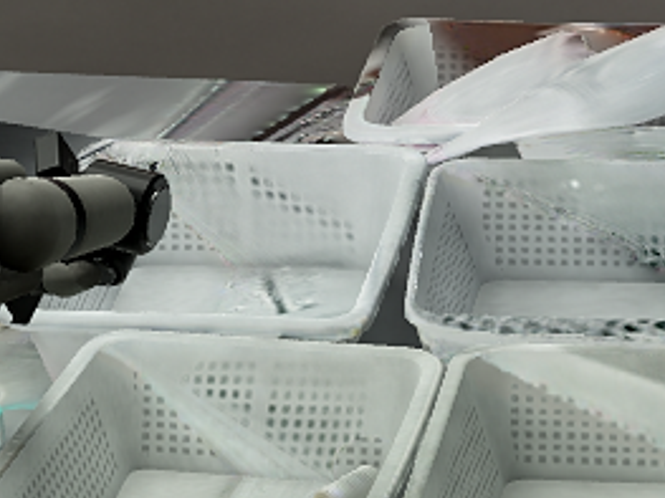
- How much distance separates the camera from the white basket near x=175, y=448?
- Depth: 466 centimeters.
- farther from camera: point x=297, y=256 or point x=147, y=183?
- I think point x=297, y=256.
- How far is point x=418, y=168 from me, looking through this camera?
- Depth: 494 centimeters.
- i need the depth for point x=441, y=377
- Depth: 456 centimeters.
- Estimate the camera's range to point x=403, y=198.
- Somewhere near 488 centimeters.
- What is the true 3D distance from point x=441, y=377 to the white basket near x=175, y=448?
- About 24 centimeters, straight-line.
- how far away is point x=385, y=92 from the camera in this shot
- Roughly 516 centimeters.
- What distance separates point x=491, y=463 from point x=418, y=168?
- I get 44 centimeters.
